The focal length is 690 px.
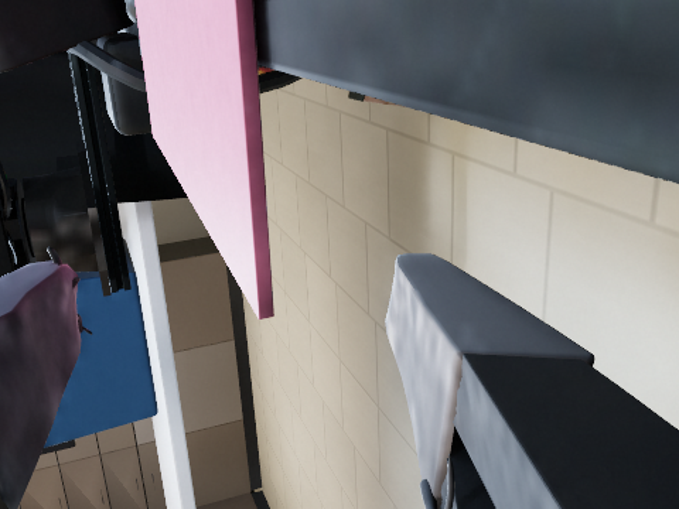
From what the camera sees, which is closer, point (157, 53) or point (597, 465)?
point (597, 465)

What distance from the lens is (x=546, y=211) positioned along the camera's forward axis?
1283 mm

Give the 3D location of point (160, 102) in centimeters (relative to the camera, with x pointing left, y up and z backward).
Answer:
(4.6, 3.9, -17.6)

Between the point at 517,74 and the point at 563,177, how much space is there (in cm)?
124.5

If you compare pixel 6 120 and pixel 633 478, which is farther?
pixel 6 120

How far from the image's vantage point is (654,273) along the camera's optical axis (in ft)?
3.50

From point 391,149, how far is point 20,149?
3.783 feet

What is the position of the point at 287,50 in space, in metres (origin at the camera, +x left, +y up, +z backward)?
(0.006, 0.025, -0.083)

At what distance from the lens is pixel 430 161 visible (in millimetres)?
1666

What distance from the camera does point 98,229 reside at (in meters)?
0.65

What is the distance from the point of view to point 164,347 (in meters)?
1.09

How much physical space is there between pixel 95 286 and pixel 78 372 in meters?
0.17

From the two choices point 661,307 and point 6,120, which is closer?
point 6,120

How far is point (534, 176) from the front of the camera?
4.266 feet

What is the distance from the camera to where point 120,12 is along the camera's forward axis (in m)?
0.22

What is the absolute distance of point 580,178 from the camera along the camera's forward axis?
1.18m

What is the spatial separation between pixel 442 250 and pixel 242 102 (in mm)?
1618
